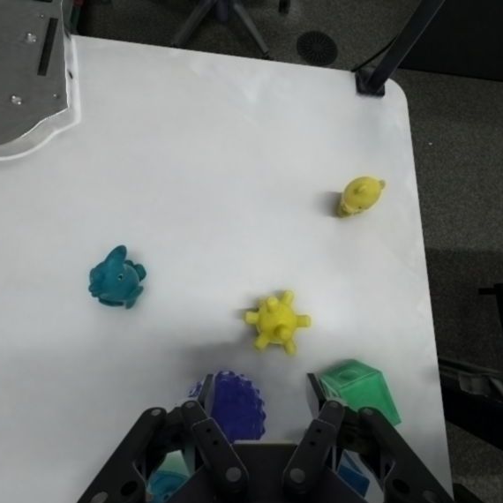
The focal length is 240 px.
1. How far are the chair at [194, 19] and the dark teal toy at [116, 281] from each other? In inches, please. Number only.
50.7
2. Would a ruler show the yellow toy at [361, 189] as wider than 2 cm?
Yes.
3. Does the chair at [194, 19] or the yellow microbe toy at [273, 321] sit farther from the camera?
chair
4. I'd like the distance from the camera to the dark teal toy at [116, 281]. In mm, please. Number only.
243
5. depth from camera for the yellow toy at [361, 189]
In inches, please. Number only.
10.5
